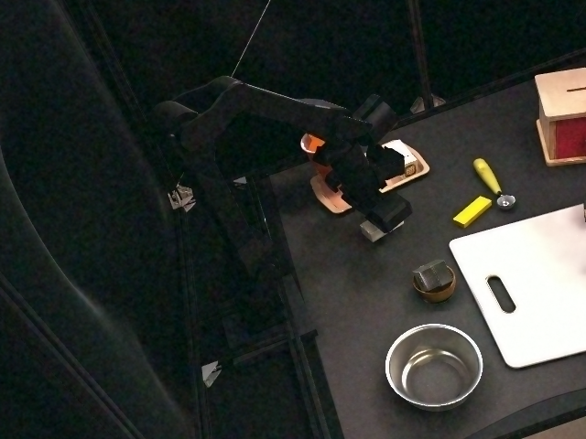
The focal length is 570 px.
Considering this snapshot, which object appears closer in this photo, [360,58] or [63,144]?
[63,144]

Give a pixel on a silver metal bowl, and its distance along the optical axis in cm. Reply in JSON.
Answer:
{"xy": [457, 342], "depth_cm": 80.3}

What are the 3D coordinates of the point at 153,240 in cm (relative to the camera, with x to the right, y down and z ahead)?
(-24.8, 3.7, 101.8)

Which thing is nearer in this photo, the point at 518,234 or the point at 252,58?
the point at 518,234

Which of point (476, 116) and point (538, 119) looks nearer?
point (538, 119)

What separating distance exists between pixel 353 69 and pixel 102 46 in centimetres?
50.4

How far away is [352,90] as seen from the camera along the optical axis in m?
1.239

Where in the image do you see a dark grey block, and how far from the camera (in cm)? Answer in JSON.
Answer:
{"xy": [428, 283], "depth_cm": 87.2}

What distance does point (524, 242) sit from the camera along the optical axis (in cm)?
93.1

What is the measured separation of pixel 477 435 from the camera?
0.726 meters

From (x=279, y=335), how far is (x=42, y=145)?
454 millimetres

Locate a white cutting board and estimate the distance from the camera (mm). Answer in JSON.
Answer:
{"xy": [547, 281], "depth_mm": 863}

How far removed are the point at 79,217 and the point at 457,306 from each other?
1.942ft

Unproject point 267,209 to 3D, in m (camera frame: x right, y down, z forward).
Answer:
(-0.053, -0.020, 1.202)

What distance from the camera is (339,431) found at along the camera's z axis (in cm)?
78.3

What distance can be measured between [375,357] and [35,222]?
52.9 centimetres

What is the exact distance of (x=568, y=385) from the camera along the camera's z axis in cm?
74.0

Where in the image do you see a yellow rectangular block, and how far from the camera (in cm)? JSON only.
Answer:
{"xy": [467, 212], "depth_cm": 101.4}

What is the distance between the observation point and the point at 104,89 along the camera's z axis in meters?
1.048

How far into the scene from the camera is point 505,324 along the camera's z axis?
0.826 m

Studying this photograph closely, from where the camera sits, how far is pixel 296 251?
3.529 feet
